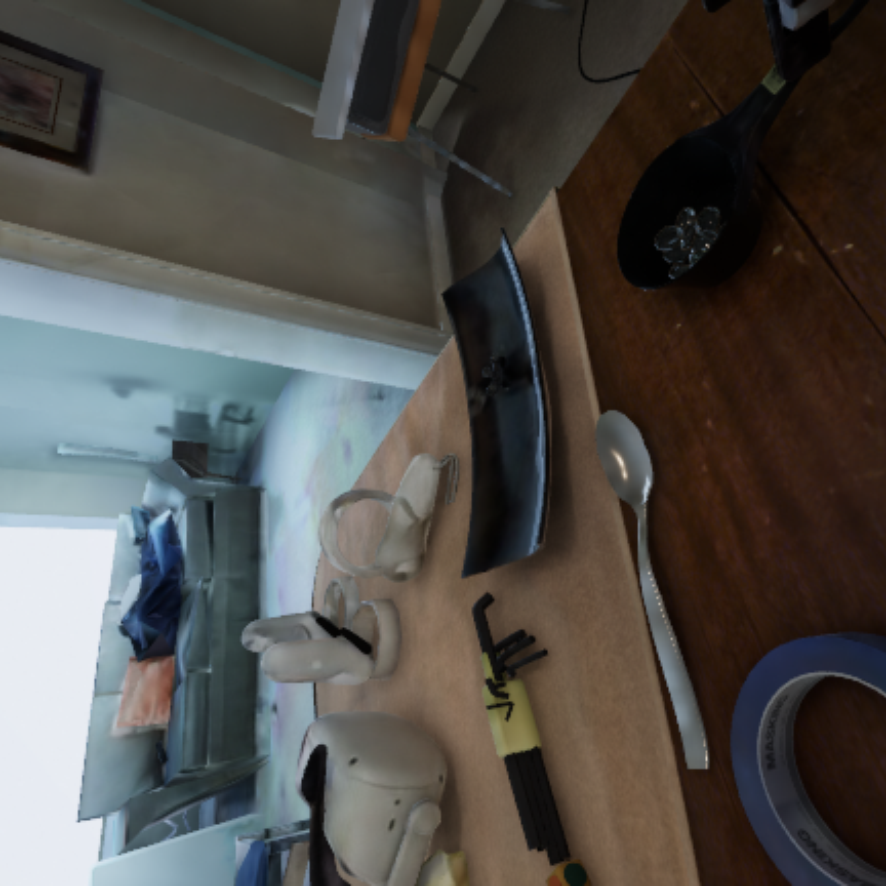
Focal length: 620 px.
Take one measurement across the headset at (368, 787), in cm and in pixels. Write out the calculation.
Physical span ≈ 14.7 cm
Edges: (358, 879), (378, 711)
Apparent span = √((378 − 358)² + (879 − 711)²) = 169 px
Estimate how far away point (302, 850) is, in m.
0.59
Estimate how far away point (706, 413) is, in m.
0.35
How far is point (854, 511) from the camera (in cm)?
27.9
